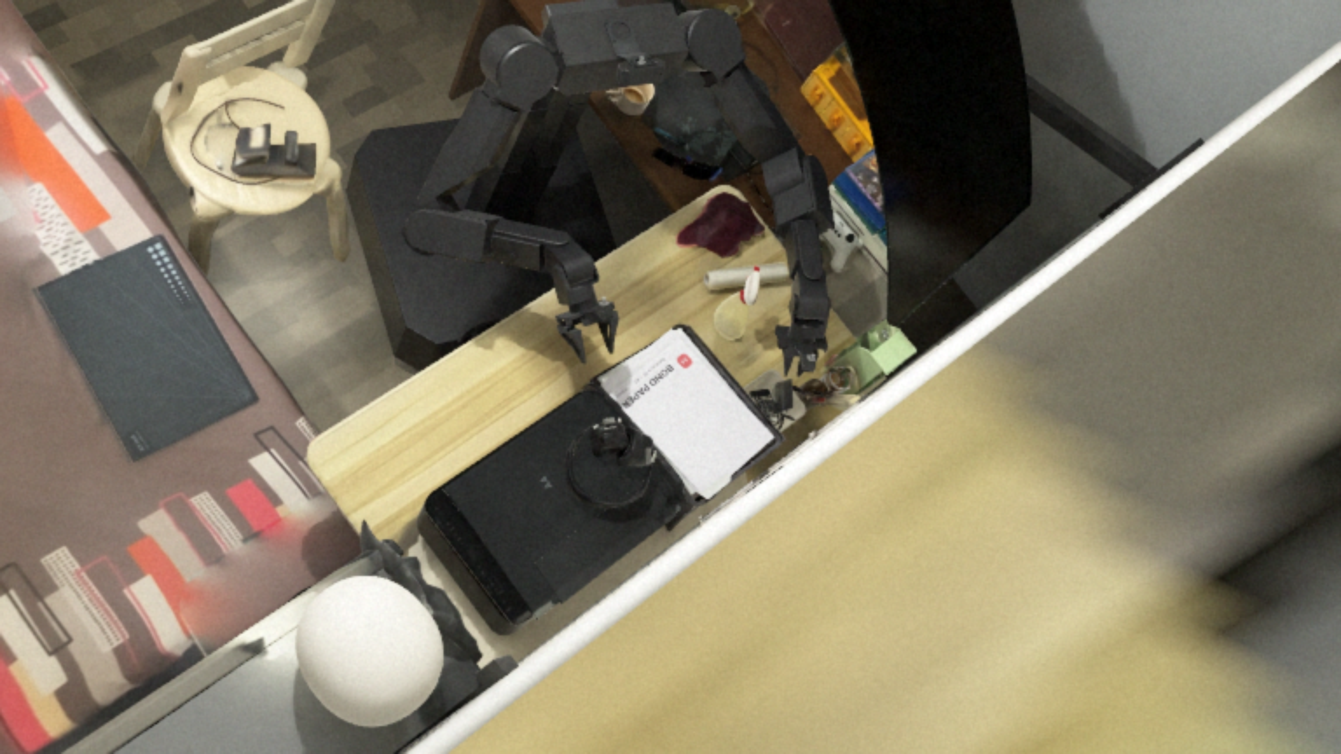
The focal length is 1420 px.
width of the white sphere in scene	0.25 m
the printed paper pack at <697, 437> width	0.29 m
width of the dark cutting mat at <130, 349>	0.30 m
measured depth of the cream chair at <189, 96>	3.21 m
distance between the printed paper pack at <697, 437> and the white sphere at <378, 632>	0.86 m
